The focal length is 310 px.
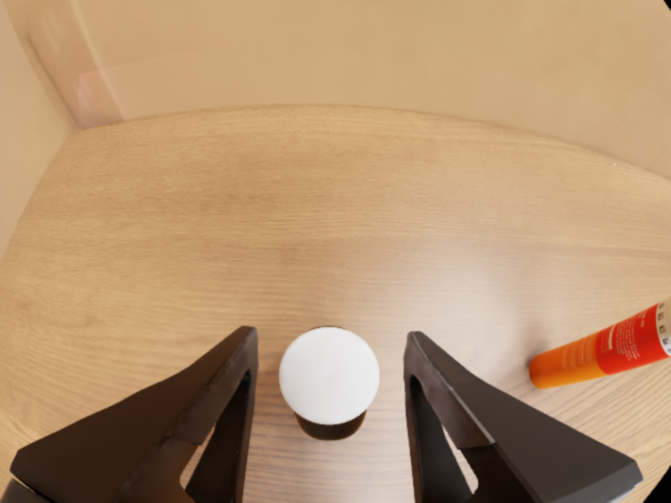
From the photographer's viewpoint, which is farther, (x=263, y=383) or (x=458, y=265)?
(x=458, y=265)

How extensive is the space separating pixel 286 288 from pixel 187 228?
102 mm

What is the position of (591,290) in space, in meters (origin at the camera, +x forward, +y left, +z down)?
(0.212, -0.237, 0.036)

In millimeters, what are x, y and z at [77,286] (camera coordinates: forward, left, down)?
(204, 231, 31)

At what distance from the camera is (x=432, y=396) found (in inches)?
2.57

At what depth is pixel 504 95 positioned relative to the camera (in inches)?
10.89

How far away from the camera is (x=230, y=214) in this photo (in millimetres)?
240

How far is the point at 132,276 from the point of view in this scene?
8.32 inches

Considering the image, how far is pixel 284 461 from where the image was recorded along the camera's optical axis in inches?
6.16

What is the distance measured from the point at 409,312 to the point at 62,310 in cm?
29.5

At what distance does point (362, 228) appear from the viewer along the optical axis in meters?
0.235

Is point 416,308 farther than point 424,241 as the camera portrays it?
No

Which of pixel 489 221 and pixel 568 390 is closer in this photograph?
pixel 568 390

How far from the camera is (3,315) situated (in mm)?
181

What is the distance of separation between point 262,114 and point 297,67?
0.063 meters

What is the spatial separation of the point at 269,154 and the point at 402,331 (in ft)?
0.636

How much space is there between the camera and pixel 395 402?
17.6 centimetres
